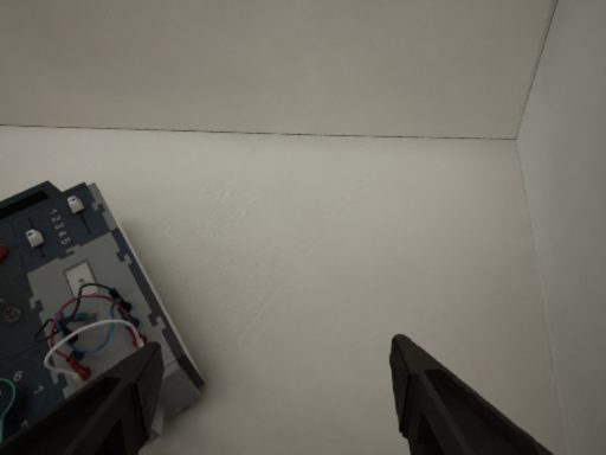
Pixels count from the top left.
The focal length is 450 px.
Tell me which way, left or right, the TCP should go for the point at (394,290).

Horizontally, the point at (394,290) is offset from the gripper to the right.

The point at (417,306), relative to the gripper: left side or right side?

Compared with the jaws, the point at (417,306) is off to the right.

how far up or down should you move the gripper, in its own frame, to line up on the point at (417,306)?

The up/down move of the end effector in its own frame that lines it up with the point at (417,306) is 9.5 inches down.

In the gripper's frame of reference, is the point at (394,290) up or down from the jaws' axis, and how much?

For the arm to point straight at the point at (394,290), its up/down shift in the end effector's frame is 9.3 inches down.

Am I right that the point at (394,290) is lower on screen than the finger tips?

No.

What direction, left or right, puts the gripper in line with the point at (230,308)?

Relative to my fingers, the point at (230,308) is on my left.

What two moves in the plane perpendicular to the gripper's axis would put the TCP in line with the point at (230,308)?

To center the point at (230,308) on the tool axis, the gripper moves 3.2 inches left and 10.1 inches down.

